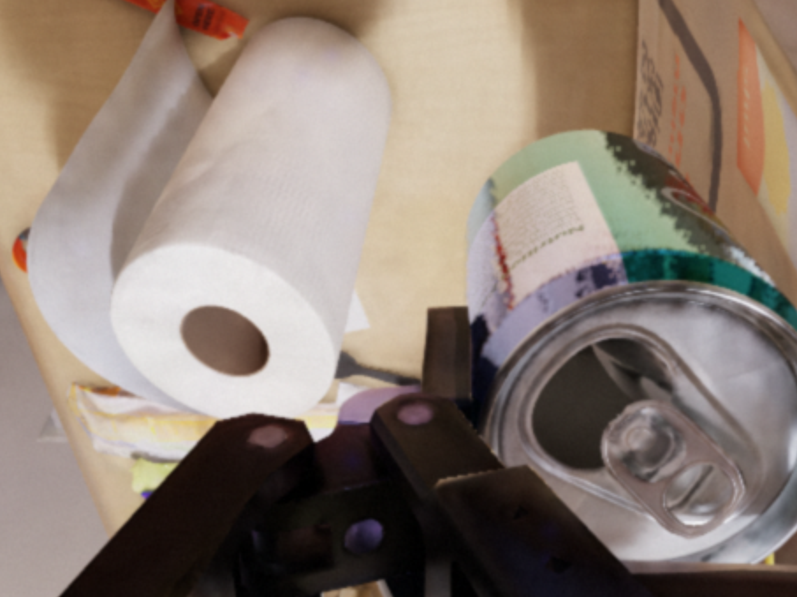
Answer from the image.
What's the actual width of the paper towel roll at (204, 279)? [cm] 15.8
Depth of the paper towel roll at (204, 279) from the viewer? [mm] 432
